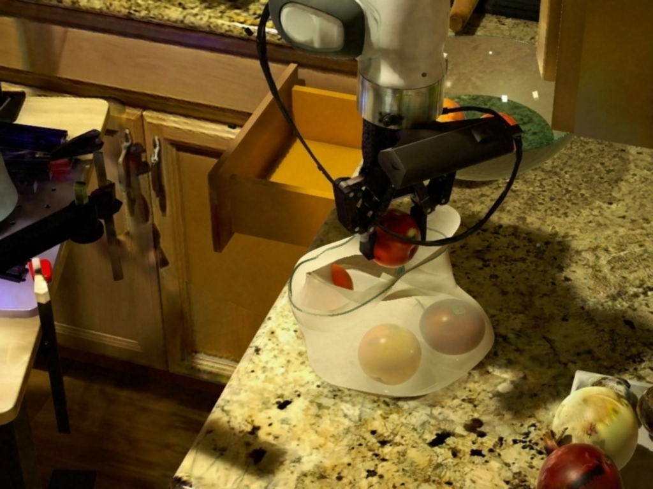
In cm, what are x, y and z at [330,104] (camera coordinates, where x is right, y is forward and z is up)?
(0.5, 224.9, 20.9)

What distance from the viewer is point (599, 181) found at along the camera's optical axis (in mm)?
1916

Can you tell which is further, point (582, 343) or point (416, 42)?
point (582, 343)

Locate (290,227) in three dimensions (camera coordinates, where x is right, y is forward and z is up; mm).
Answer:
(-50, 2086, 23)

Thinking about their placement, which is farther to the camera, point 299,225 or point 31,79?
point 31,79

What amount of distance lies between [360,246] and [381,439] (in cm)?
21.0

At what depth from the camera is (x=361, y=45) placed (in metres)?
1.450

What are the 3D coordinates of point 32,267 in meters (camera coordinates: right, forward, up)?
(-0.363, 1.857, -0.028)

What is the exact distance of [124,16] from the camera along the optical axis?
232.7cm

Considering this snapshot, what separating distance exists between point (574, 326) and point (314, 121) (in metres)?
0.713

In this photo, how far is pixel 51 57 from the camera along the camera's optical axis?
245.7 cm

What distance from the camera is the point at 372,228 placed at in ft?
5.184

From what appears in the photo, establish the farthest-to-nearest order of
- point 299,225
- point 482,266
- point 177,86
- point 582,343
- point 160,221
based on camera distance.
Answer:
point 160,221 → point 177,86 → point 299,225 → point 482,266 → point 582,343

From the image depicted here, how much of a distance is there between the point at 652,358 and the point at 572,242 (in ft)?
0.718

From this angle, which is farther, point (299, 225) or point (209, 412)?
point (209, 412)

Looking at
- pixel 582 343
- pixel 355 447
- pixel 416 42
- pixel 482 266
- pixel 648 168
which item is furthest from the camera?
pixel 648 168

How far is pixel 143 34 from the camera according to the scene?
236.6 cm

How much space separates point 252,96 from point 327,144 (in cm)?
16.1

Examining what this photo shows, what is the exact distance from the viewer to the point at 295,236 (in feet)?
6.866

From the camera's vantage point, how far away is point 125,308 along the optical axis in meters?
2.767

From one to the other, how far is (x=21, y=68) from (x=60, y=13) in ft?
0.466

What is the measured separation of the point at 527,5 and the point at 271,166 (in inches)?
17.95

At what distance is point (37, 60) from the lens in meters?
2.470
